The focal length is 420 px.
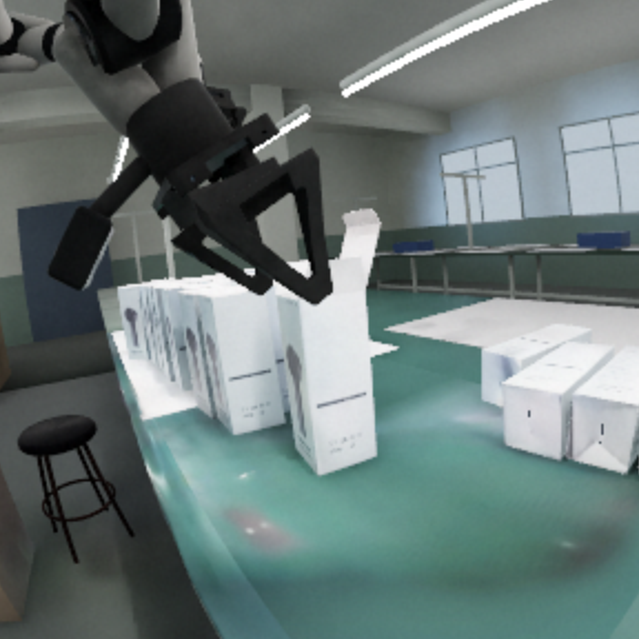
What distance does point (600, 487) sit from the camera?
11.45 inches

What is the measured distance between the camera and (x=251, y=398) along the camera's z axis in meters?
0.513

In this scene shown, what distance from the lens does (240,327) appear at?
495 millimetres

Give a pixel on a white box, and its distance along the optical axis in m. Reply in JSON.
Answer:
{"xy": [329, 407], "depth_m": 0.393}

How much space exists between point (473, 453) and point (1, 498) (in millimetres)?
1433

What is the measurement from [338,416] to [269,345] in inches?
6.09

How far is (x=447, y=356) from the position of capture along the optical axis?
0.745 metres

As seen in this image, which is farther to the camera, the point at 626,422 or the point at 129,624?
the point at 129,624

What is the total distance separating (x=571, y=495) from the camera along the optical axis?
29.2 cm

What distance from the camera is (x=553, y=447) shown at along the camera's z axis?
0.353m

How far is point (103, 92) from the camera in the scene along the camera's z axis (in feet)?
0.590

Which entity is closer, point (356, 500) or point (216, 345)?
point (356, 500)

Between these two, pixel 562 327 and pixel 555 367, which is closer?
pixel 555 367

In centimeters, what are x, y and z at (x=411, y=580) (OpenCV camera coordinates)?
(6.3, 18.0, 24.4)

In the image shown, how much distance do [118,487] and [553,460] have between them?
1.846 m

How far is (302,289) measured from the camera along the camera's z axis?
218 millimetres

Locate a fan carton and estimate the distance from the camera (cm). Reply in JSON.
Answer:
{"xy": [136, 320], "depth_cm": 91.5}

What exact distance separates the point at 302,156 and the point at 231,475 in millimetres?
340

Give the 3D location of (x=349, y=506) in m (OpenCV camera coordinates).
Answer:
(0.026, 0.166, 0.343)
